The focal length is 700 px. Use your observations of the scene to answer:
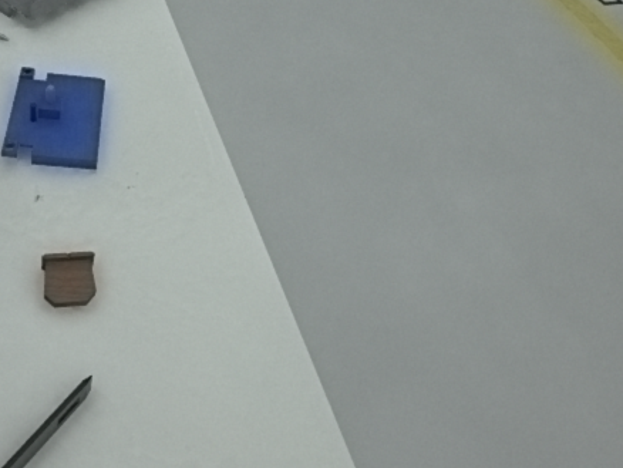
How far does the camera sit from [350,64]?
1968 mm

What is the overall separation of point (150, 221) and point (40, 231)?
9.2 cm

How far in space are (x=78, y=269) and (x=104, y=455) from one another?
0.449ft

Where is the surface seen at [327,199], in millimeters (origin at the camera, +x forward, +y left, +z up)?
(1603, -27, 82)

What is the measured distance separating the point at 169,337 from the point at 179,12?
1605mm

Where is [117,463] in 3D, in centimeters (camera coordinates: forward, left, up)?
(45.1, 12.7, -14.6)

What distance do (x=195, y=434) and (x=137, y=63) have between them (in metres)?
0.403

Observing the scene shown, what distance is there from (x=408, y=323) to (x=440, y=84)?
837 millimetres

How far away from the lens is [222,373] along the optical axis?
0.514 metres

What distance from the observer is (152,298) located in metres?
0.535

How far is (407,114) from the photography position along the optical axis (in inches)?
74.20

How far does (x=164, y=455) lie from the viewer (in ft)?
1.522

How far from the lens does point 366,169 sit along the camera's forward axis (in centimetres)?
170.2

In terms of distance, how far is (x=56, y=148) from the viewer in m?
0.584

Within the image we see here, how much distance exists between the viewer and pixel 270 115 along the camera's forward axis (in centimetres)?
173.6

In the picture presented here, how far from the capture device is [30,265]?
0.519 metres

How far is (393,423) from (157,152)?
32.36 inches

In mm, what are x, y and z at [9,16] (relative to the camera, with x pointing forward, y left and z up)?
(697, 330, 238)
